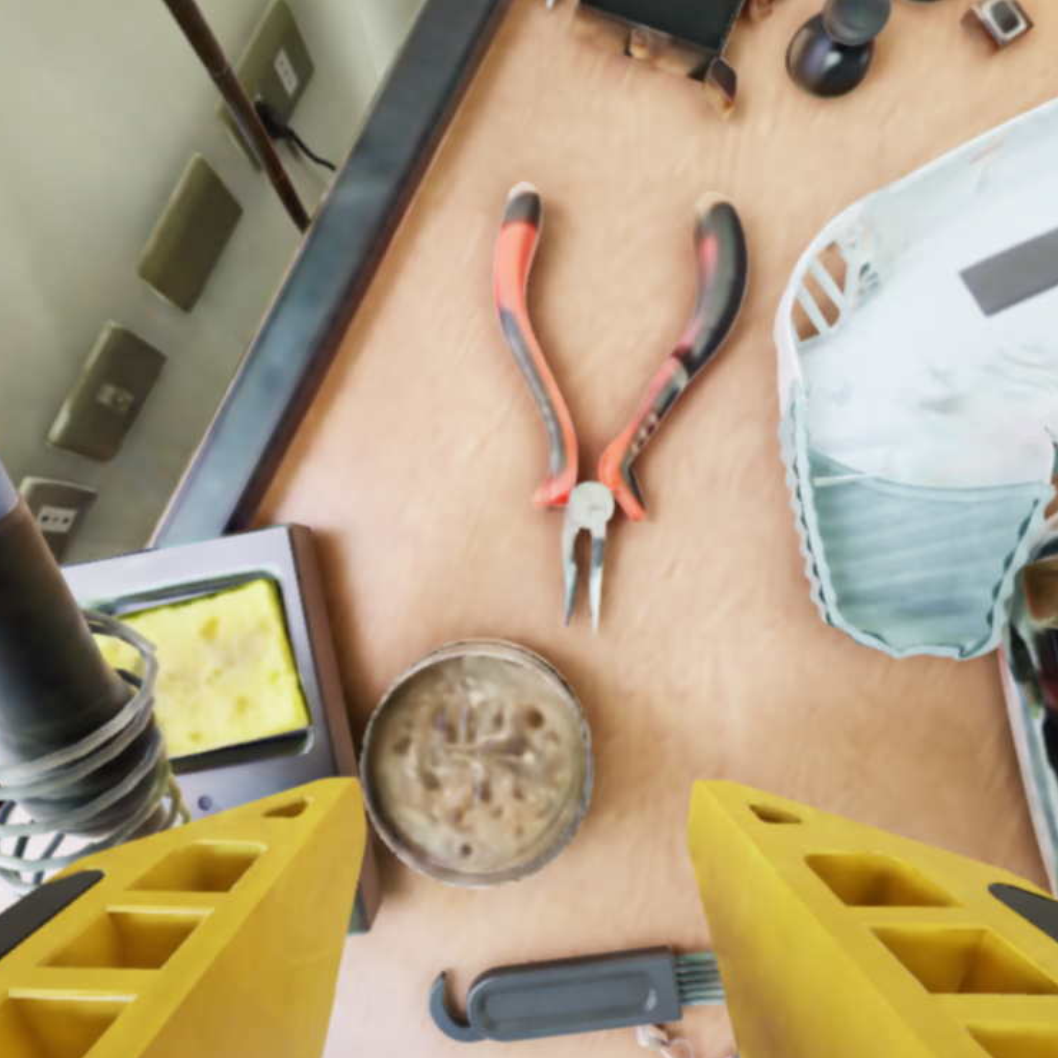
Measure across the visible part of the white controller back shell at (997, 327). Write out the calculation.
True span ≈ 13.1 cm
Opposite edges: (997, 127), (997, 646)
Span in pixels = 646 − 127 = 519 px
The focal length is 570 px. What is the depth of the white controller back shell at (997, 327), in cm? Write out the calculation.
Depth = focal length × true span / span in pixels = 570 × 13.1 / 519 = 14.4 cm
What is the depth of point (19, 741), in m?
0.081
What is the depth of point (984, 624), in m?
0.142
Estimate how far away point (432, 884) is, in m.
0.172
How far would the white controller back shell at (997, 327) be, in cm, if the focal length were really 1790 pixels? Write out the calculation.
Depth = focal length × true span / span in pixels = 1790 × 13.1 / 519 = 45.2 cm
